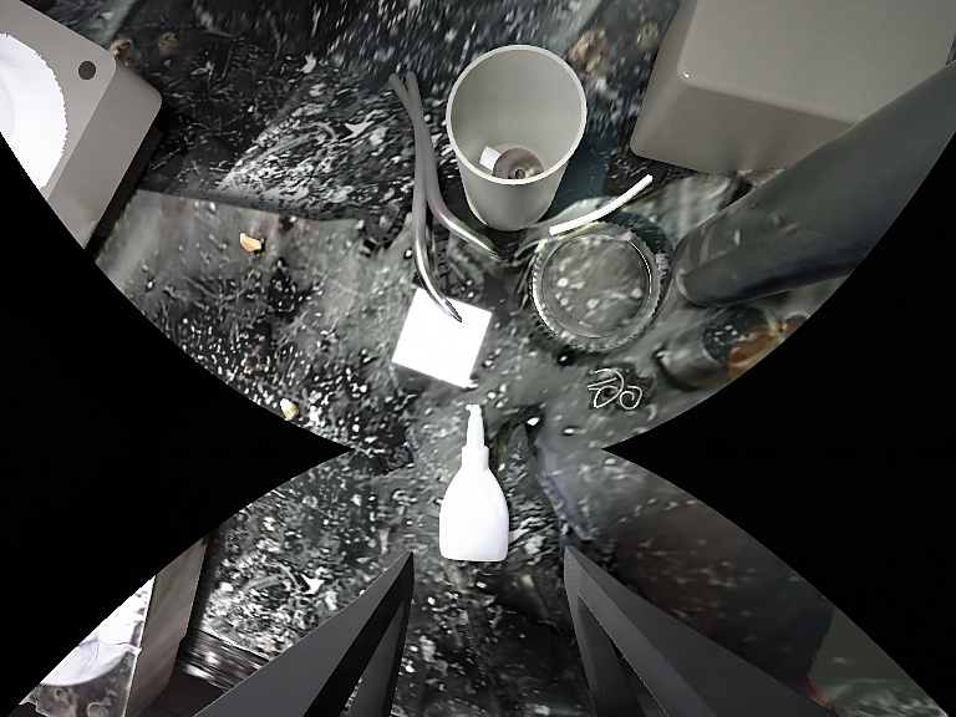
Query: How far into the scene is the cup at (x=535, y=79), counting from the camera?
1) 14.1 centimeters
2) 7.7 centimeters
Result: 1) 14.1 centimeters
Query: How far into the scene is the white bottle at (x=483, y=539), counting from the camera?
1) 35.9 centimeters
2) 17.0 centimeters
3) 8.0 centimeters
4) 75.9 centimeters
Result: 2) 17.0 centimeters
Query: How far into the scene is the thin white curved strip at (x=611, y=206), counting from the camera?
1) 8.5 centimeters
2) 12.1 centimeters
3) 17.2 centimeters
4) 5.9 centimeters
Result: 3) 17.2 centimeters
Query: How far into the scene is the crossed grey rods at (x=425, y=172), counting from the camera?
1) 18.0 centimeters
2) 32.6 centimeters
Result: 1) 18.0 centimeters
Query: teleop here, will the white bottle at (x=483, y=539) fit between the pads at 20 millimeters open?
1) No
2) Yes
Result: 1) No
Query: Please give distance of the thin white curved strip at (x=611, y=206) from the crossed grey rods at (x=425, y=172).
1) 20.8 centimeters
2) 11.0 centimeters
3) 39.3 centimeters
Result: 2) 11.0 centimeters
